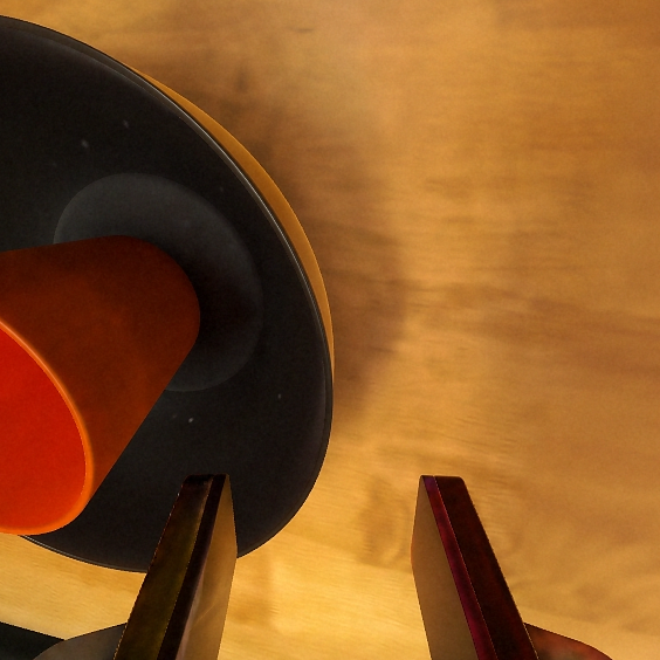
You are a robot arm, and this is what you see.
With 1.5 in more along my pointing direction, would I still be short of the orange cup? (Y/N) N.
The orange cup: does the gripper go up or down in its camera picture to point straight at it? Up.
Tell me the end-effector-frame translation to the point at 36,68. Left 3.1 in / up 3.0 in / forward 3.3 in.
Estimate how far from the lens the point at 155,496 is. 7.5 in.
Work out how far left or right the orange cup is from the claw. Left 2.4 in.
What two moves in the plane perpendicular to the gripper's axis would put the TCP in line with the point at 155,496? Left 2.7 in / down 3.0 in.
